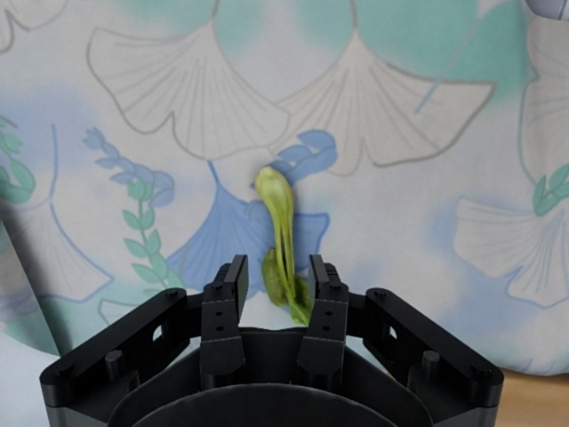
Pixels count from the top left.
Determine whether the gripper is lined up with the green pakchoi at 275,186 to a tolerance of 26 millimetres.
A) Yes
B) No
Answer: B
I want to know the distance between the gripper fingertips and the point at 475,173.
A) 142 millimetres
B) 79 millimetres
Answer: A
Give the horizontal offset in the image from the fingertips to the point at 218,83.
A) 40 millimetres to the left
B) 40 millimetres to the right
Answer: A
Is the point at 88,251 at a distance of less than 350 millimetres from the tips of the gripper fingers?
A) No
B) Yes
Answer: B
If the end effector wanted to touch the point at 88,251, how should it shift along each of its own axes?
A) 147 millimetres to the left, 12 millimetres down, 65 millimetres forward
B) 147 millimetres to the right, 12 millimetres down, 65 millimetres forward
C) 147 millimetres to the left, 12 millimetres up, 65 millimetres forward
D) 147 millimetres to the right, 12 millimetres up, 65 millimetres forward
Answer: A
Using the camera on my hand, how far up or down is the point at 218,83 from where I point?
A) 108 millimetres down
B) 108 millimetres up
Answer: B
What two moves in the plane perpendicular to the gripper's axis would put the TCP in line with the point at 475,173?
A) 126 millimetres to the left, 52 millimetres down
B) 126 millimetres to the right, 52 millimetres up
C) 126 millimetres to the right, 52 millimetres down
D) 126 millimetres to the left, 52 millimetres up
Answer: B
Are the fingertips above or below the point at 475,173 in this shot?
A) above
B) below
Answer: B
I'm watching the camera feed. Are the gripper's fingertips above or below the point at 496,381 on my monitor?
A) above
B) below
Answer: A
